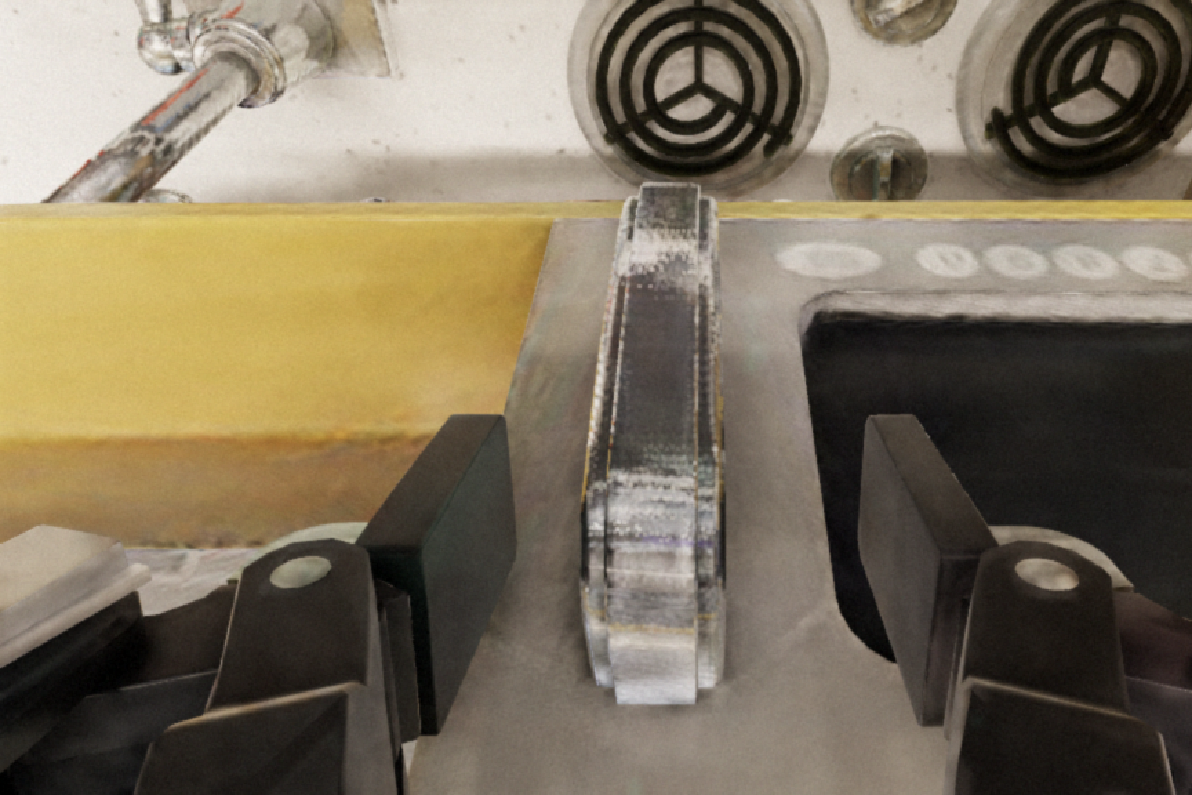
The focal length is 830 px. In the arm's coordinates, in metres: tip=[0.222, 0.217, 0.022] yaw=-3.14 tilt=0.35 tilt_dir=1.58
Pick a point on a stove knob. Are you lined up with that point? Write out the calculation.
Stove knob: at (882, 175)
Going straight down, the gripper lands at: (690, 220)
Error right in the picture ≈ 0.099 m
Error up in the picture ≈ -0.123 m (measured parallel to the ground, though from here the point appears above the landing spot)
Picture right, in the arm's axes = (cos(yaw), sin(yaw)) = (cos(-3.14), sin(-3.14)) = (-1.000, -0.002)
Picture up, in the arm's axes = (-sin(yaw), cos(yaw)) = (0.002, -1.000)
Move = error right × picture right + error up × picture up = 0.099 × (-1.000, -0.002) + (-0.123) × (0.002, -1.000) = (-0.099, 0.123) m
Goal = tip + move = (0.222, 0.217) + (-0.099, 0.123) = (0.123, 0.340) m
Distance to move = √((-0.099)² + 0.123²) = 0.158 m
Lined up (within 0.02 m)? 0.158 ≥ 0.02, so no
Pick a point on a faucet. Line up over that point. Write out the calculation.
Faucet: at (104, 177)
Going straight down, the gripper lands at: (690, 220)
Error right in the picture ≈ -0.200 m
Error up in the picture ≈ -0.047 m (measured parallel to the ground, though from here the point appears above the landing spot)
Picture right, in the arm's axes = (cos(yaw), sin(yaw)) = (cos(-3.14), sin(-3.14)) = (-1.000, -0.002)
Picture up, in the arm's axes = (-sin(yaw), cos(yaw)) = (0.002, -1.000)
Move = error right × picture right + error up × picture up = -0.200 × (-1.000, -0.002) + (-0.047) × (0.002, -1.000) = (0.200, 0.047) m
Goal = tip + move = (0.222, 0.217) + (0.200, 0.047) = (0.422, 0.264) m
Distance to move = √(0.200² + 0.047²) = 0.205 m
Lined up before moving (within 0.02 m)? 0.205 ≥ 0.02, so no
